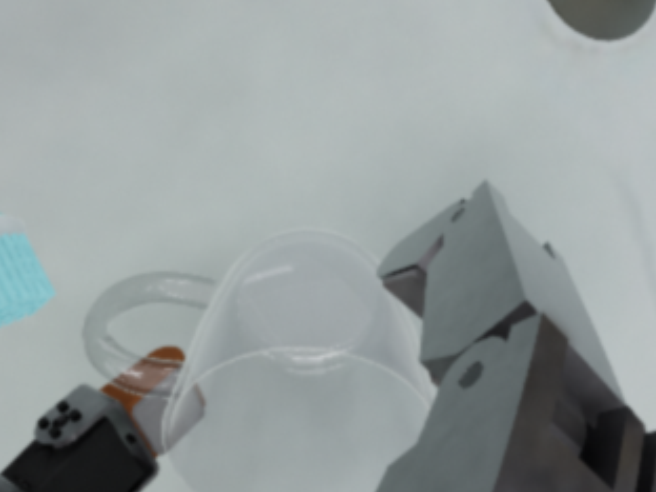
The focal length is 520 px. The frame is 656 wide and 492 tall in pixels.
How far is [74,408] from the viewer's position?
0.468 ft

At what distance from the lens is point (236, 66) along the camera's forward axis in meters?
0.196

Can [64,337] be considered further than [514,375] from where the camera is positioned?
Yes

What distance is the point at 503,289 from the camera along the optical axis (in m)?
0.083

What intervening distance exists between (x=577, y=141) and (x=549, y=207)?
0.032 m

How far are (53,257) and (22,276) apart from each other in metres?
0.180

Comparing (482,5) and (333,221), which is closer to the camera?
(482,5)

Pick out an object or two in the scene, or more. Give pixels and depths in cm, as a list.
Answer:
- clear cup (333, 419): 19.4 cm

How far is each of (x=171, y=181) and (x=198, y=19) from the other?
70 millimetres

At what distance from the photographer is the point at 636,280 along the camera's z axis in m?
0.242

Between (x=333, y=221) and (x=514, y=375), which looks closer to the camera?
(x=514, y=375)

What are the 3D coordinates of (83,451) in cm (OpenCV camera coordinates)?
(-7.2, 6.0, 13.3)

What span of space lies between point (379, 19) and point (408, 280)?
0.356ft

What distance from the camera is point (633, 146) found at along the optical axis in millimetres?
212

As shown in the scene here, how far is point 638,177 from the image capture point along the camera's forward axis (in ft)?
0.716

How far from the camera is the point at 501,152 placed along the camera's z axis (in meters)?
0.214

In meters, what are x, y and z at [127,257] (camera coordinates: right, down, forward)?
(-0.093, 0.004, 0.230)

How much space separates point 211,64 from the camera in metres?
0.195
